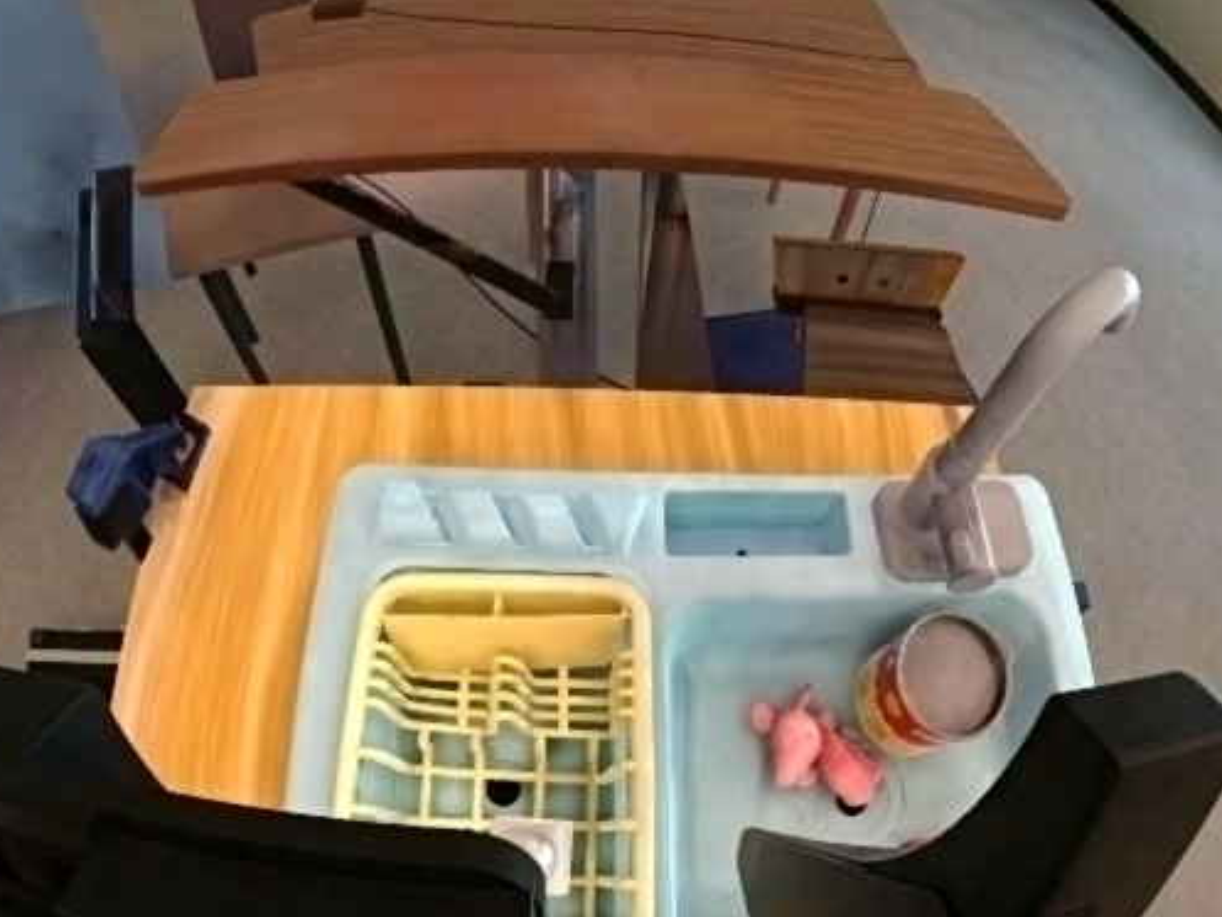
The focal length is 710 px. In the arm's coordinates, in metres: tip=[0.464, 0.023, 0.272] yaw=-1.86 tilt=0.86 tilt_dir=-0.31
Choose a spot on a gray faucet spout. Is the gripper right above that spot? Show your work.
Gray faucet spout: at (1100, 308)
Going straight down, the gripper lands at: (573, 847)
Offset right in the picture ≈ 0.188 m
Offset up in the picture ≈ 0.156 m
Picture right, in the arm's axes = (cos(yaw), sin(yaw)) = (cos(-1.86), sin(-1.86)) = (-0.285, -0.958)
Picture up, in the arm's axes = (-sin(yaw), cos(yaw)) = (0.958, -0.285)
Move = offset right × picture right + offset up × picture up = 0.188 × (-0.285, -0.958) + 0.156 × (0.958, -0.285) = (0.096, -0.225) m
New position = tip + move = (0.464, 0.023) + (0.096, -0.225) = (0.560, -0.202) m
Length of the move = √(0.096² + (-0.225)²) = 0.245 m
Lined up (within 0.02 m)? 0.245 ≥ 0.02, so no
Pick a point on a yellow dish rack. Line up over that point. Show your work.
Yellow dish rack: at (517, 640)
Going straight down, the gripper lands at: (573, 847)
Offset right in the picture ≈ -0.026 m
Offset up in the picture ≈ 0.094 m
Picture right, in the arm's axes = (cos(yaw), sin(yaw)) = (cos(-1.86), sin(-1.86)) = (-0.285, -0.958)
Picture up, in the arm's axes = (-sin(yaw), cos(yaw)) = (0.958, -0.285)
Move = offset right × picture right + offset up × picture up = -0.026 × (-0.285, -0.958) + 0.094 × (0.958, -0.285) = (0.097, -0.002) m
New position = tip + move = (0.464, 0.023) + (0.097, -0.002) = (0.561, 0.021) m
Length of the move = √(0.097² + (-0.002)²) = 0.097 m
Already lined up (within 0.02 m)? 0.097 ≥ 0.02, so no
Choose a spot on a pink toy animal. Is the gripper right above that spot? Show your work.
Pink toy animal: at (854, 783)
Going straight down, the gripper lands at: (573, 847)
Offset right in the picture ≈ 0.138 m
Offset up in the picture ≈ 0.024 m
Picture right, in the arm's axes = (cos(yaw), sin(yaw)) = (cos(-1.86), sin(-1.86)) = (-0.285, -0.958)
Picture up, in the arm's axes = (-sin(yaw), cos(yaw)) = (0.958, -0.285)
Move = offset right × picture right + offset up × picture up = 0.138 × (-0.285, -0.958) + 0.024 × (0.958, -0.285) = (-0.016, -0.139) m
New position = tip + move = (0.464, 0.023) + (-0.016, -0.139) = (0.448, -0.116) m
Length of the move = √((-0.016)² + (-0.139)²) = 0.140 m
Lined up (within 0.02 m)? 0.140 ≥ 0.02, so no
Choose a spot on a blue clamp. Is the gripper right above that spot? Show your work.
Blue clamp: at (134, 458)
Going straight down, the gripper lands at: (573, 847)
Offset right in the picture ≈ -0.267 m
Offset up in the picture ≈ 0.192 m
Picture right, in the arm's axes = (cos(yaw), sin(yaw)) = (cos(-1.86), sin(-1.86)) = (-0.285, -0.958)
Picture up, in the arm's axes = (-sin(yaw), cos(yaw)) = (0.958, -0.285)
Move = offset right × picture right + offset up × picture up = -0.267 × (-0.285, -0.958) + 0.192 × (0.958, -0.285) = (0.260, 0.201) m
New position = tip + move = (0.464, 0.023) + (0.260, 0.201) = (0.724, 0.224) m
Length of the move = √(0.260² + 0.201²) = 0.329 m
Lined up (within 0.02 m)? 0.329 ≥ 0.02, so no
